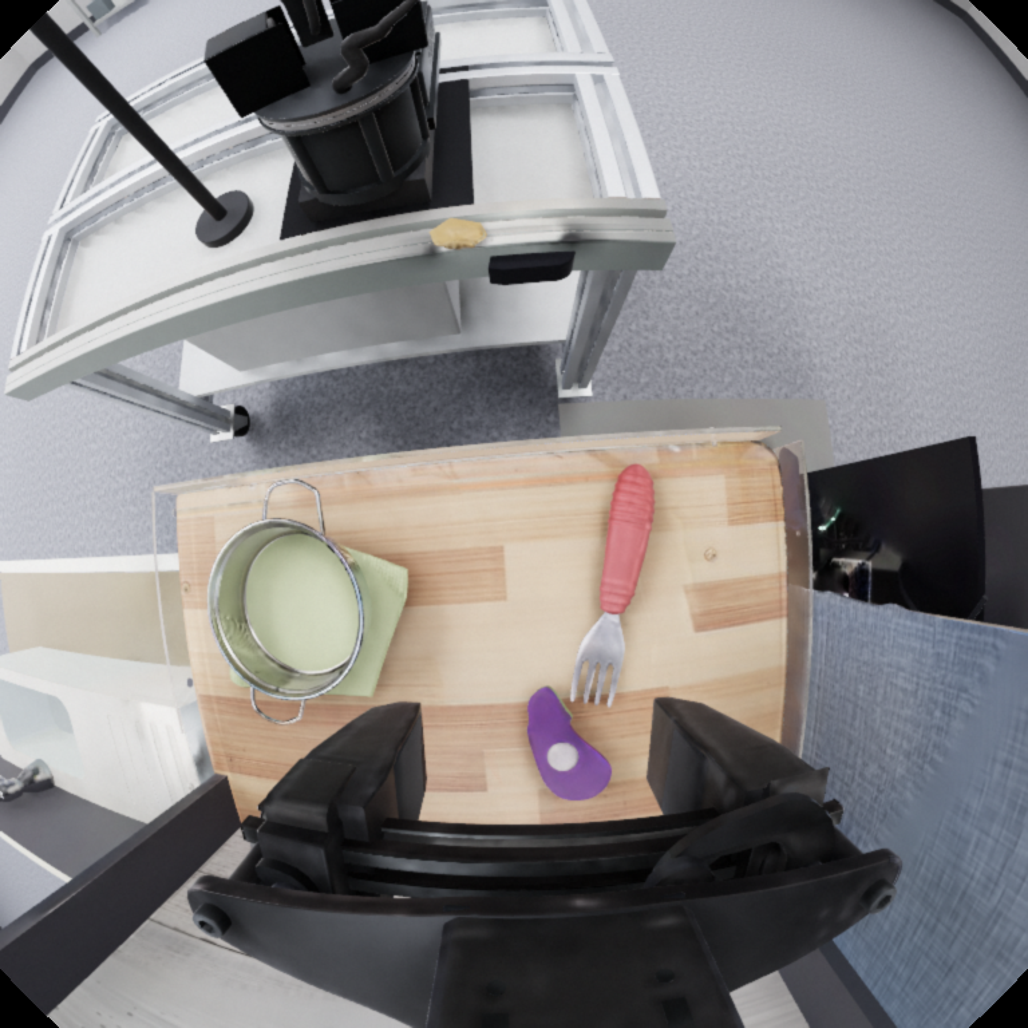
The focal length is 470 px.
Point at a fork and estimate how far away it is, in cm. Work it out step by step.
Position in the image: (623, 536)
Edge pixels: (598, 662), (641, 465)
Span in the image = sqrt((641 - 598)^2 + (662 - 465)^2) = 202 px
Real span: about 10.9 cm
Distance from the camera = focal length * real span / span in the image = 470 * 10.9 / 202 = 25.4 cm
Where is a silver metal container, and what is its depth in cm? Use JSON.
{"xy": [236, 631], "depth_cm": 23.1}
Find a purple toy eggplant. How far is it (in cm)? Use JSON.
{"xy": [568, 774], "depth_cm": 23.0}
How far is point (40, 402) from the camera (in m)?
0.803
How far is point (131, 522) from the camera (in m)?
0.780
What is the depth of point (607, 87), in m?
0.275
